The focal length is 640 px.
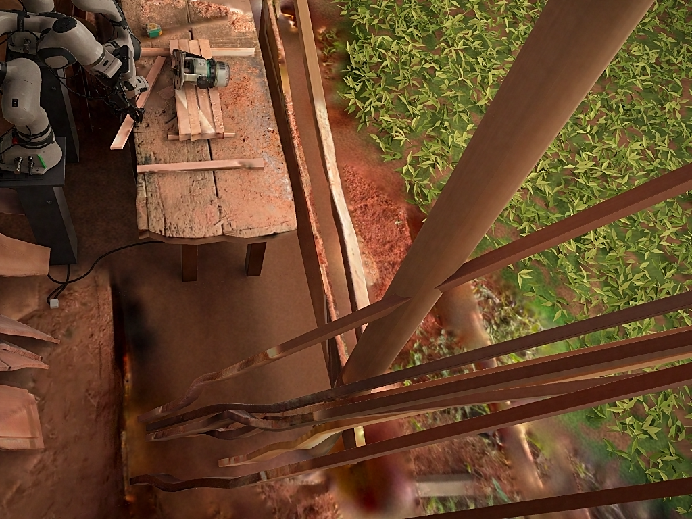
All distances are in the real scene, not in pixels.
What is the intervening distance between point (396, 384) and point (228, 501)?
2.923 ft

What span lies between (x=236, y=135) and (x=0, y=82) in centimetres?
90.0

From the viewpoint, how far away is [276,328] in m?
3.086

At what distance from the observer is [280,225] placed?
8.275 ft

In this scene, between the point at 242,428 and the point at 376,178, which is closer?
the point at 242,428

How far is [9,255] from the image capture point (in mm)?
2677

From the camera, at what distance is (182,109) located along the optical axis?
2.640 m

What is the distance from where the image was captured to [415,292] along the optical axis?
145.8 centimetres

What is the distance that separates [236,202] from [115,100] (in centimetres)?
62.7

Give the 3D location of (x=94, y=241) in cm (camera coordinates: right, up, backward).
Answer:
(-121.0, 8.6, -309.6)

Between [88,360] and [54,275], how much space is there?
456 mm

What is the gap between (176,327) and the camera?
2972 millimetres

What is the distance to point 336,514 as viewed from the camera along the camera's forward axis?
8.900ft

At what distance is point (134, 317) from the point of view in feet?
9.655

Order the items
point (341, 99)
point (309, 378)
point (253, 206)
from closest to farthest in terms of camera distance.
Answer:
point (253, 206)
point (309, 378)
point (341, 99)

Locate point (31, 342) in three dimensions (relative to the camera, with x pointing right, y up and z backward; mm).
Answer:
(-1367, -360, -2791)

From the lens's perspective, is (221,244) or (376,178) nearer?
(221,244)
